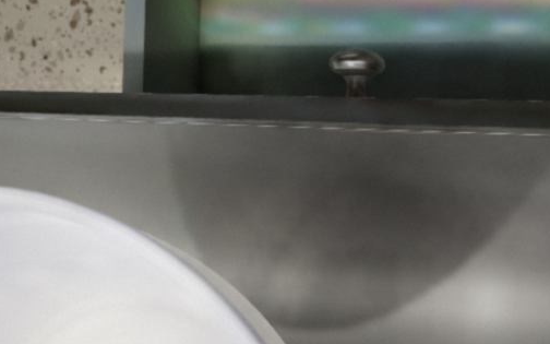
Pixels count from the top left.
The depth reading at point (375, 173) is 23 cm.
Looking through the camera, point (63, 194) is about 27 cm away.
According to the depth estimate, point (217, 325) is 18 cm from the camera.
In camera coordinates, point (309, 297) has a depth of 24 cm.
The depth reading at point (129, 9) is 67 cm.
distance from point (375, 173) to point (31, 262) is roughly 10 cm
